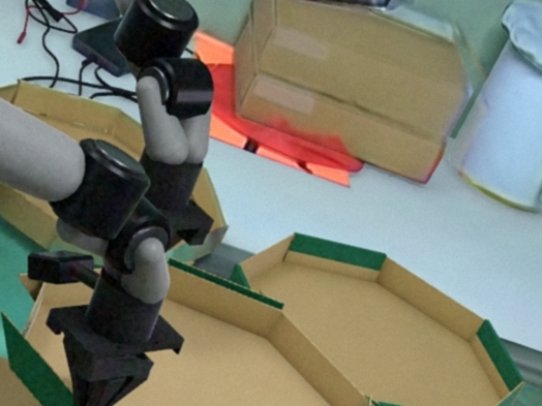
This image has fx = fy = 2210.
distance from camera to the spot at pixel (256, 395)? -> The distance between the lens and the spot at pixel (256, 395) is 2.08 m.
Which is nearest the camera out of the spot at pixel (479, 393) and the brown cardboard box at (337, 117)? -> Weighing the spot at pixel (479, 393) against the brown cardboard box at (337, 117) for camera distance, the nearer is the spot at pixel (479, 393).
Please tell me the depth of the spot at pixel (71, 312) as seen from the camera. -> Relative to the camera, the spot at pixel (71, 312) sits at a depth of 1.84 m.
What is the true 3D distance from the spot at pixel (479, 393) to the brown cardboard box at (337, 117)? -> The 3D distance between the spot at pixel (479, 393) and the brown cardboard box at (337, 117) comes to 0.56 m.
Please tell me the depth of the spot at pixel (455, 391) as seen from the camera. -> In this image, the depth of the spot at pixel (455, 391) is roughly 2.42 m.
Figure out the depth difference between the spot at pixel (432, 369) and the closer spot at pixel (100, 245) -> How much farther the spot at pixel (432, 369) is than the spot at pixel (100, 245) from the camera: 0.69 m.
